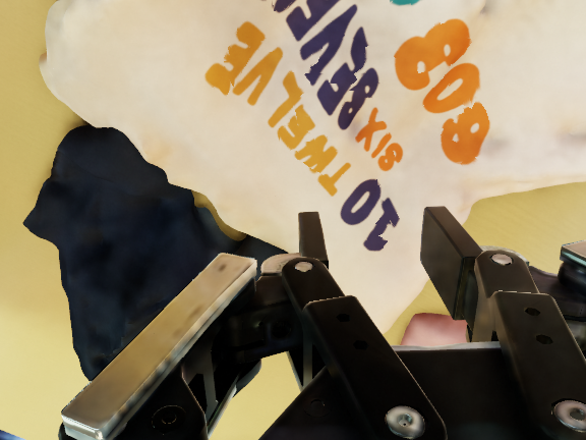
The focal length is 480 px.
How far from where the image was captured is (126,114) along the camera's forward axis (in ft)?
1.080

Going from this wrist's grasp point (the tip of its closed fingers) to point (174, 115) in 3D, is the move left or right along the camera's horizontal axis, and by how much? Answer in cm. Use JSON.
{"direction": "left", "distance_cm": 10.4}

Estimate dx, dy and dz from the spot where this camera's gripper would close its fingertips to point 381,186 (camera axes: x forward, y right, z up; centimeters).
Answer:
(17.4, 3.5, 2.8)

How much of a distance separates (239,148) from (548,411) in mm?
282

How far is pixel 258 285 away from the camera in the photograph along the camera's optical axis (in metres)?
0.128

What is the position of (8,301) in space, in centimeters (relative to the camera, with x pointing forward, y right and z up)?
(60.2, -36.1, -10.4)

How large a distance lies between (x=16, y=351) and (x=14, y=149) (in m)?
0.413

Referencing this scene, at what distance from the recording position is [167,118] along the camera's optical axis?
31.7 cm

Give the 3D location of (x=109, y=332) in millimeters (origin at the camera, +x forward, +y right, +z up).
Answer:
(396, -152, -93)

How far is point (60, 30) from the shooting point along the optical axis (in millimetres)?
272

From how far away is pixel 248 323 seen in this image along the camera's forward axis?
0.119 m

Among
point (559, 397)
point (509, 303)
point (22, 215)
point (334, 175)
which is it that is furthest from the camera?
point (22, 215)

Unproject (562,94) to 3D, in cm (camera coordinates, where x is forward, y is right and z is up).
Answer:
(28.8, 15.6, 7.3)

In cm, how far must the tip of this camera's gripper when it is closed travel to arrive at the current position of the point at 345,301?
7.3

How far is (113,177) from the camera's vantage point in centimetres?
36.2

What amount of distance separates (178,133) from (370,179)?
0.451ft

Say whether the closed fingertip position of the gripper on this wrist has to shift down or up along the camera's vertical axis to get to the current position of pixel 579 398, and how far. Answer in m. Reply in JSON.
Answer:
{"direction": "down", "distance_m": 0.023}

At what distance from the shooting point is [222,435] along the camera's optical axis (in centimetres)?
75.6

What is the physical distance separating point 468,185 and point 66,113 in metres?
0.307

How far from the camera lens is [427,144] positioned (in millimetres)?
326

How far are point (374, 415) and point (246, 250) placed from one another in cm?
33.6

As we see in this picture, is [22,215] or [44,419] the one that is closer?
[22,215]

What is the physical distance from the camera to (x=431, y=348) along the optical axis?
0.101 meters

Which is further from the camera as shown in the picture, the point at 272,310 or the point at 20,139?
the point at 20,139

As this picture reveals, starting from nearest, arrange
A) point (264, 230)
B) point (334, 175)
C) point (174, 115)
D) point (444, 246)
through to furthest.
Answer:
point (444, 246), point (174, 115), point (334, 175), point (264, 230)

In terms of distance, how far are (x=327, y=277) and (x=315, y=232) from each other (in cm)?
3.2
